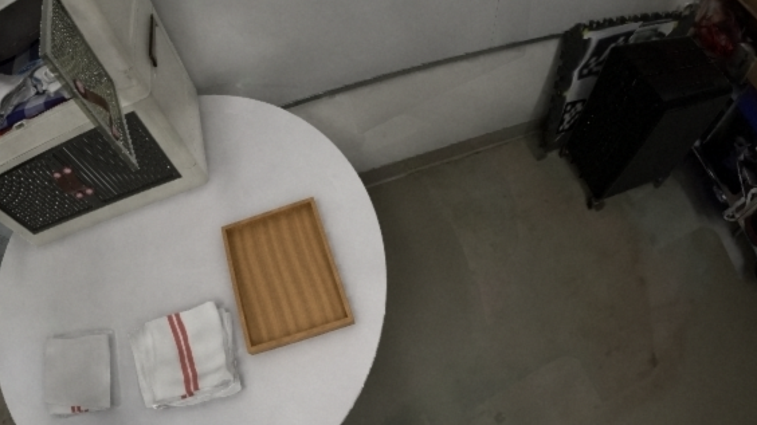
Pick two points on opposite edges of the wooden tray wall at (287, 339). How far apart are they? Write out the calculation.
True size ~ 16.6 cm
Endpoints: (252, 350), (350, 320)
Size in pixels = sqrt((350 - 252)**2 + (350 - 320)**2) = 102 px
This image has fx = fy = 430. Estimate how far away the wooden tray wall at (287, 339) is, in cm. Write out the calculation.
Depth = focal length * true size / size in pixels = 430 * 16.6 / 102 = 70.0 cm
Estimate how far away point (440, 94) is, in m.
1.327
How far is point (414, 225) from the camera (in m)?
1.568
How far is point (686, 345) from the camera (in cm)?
119.2
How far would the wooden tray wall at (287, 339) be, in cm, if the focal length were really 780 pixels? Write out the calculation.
Depth = focal length * true size / size in pixels = 780 * 16.6 / 102 = 126.9 cm
